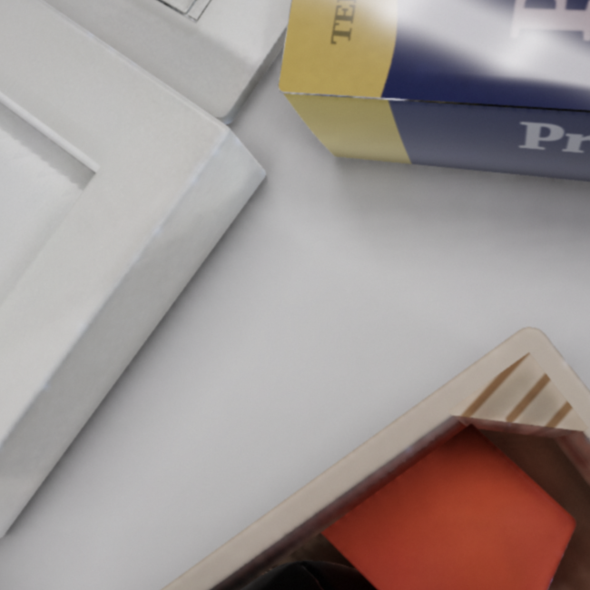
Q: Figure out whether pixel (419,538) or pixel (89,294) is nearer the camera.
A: Pixel (419,538)
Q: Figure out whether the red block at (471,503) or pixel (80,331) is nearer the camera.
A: The red block at (471,503)
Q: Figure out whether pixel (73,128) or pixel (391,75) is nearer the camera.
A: Pixel (391,75)
